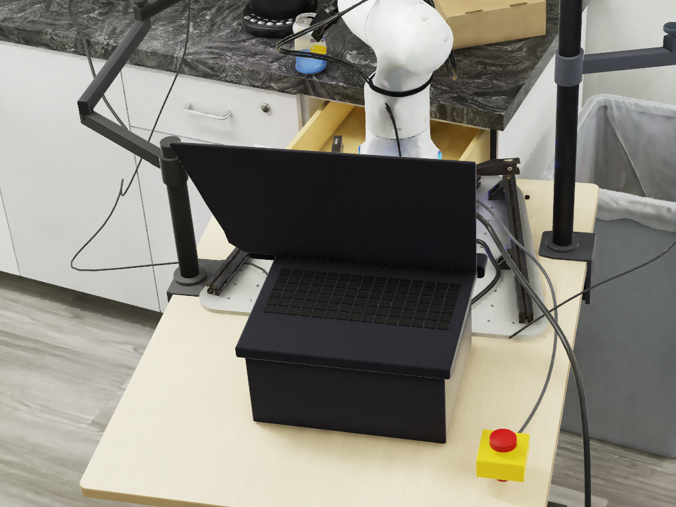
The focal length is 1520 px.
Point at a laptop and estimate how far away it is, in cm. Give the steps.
Pixel: (339, 296)
Endpoints: (318, 365), (332, 152)
Apparent size = √((332 - 318)² + (365 - 152)²) = 213 px
True size ≈ 32.3 cm
Depth = focal length × true size / apparent size = 1520 × 32.3 / 213 = 230.5 cm
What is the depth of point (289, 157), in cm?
229.2
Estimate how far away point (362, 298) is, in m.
2.309
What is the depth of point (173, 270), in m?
3.742
